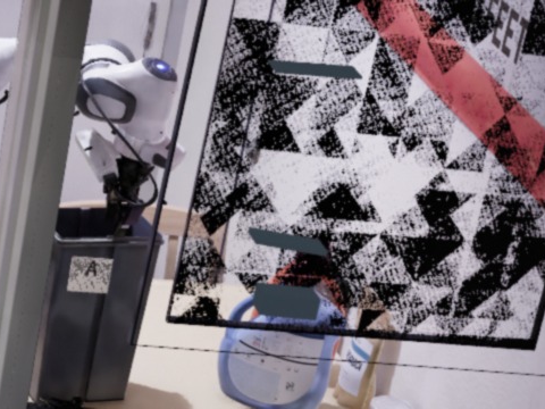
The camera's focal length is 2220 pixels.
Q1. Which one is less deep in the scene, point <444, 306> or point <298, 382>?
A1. Point <444, 306>.

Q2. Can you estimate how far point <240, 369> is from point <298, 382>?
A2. 0.12 m.

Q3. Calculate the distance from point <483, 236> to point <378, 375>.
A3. 1.38 m.

